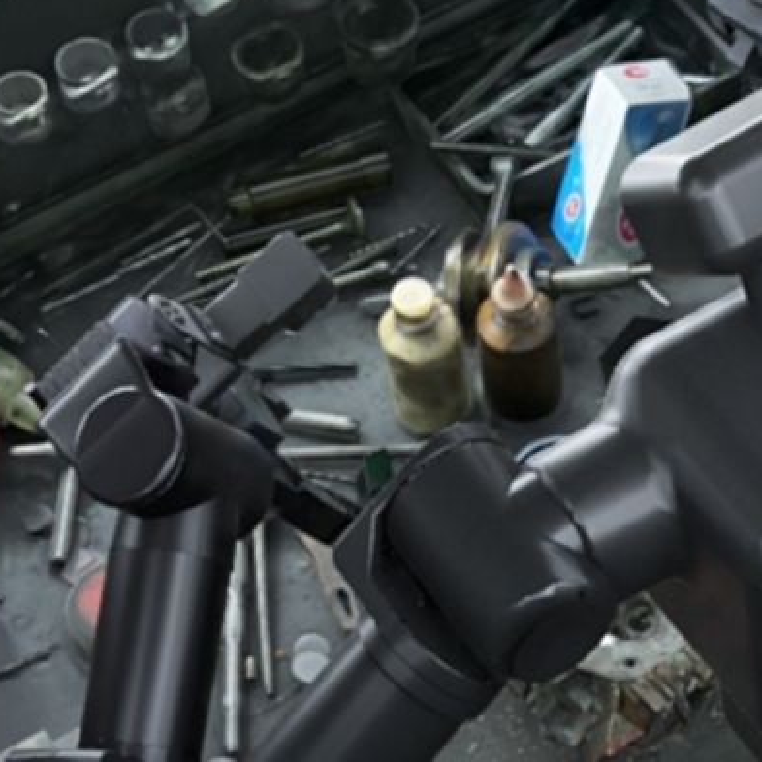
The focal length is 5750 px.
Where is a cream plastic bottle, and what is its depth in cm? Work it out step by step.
Location: (441, 379)
Edges: (387, 374), (465, 357)
Size in the image = √((465 − 387)² + (374 − 357)²) = 80 px
Physical size ≈ 5.5 cm
Distance = focal length × physical size / size in the image = 5750 × 5.5 / 80 = 395.3 cm
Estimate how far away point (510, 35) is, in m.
4.209
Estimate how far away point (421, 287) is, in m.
3.958
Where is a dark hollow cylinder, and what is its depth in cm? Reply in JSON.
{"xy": [377, 26], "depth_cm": 417.0}
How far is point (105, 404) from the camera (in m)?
3.490
